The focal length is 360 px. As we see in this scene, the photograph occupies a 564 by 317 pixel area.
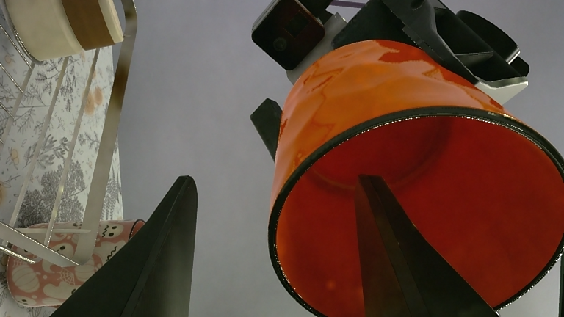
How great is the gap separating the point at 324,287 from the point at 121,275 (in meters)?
0.076

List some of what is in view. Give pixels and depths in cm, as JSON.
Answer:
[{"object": "metal wire dish rack", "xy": [88, 238], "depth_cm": 30.0}]

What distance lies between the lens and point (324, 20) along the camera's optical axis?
279 millimetres

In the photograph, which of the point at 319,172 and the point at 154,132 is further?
the point at 154,132

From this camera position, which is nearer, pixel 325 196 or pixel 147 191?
pixel 325 196

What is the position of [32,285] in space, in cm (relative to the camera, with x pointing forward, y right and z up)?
(35.5, -24.4, -12.4)

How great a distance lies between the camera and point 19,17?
0.315m

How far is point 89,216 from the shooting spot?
12.21 inches

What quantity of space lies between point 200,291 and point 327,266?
718mm

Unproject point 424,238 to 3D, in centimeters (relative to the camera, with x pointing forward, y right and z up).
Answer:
(9.7, 3.8, -2.2)

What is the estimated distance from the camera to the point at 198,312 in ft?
2.604

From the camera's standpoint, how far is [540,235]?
0.115 metres

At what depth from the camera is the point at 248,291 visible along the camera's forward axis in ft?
2.617

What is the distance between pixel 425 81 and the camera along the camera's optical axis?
102 mm

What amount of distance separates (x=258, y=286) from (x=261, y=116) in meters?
0.630

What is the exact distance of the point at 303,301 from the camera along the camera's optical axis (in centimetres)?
12.2

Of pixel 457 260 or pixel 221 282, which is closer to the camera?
pixel 457 260

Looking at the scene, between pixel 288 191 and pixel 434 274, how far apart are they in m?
0.041
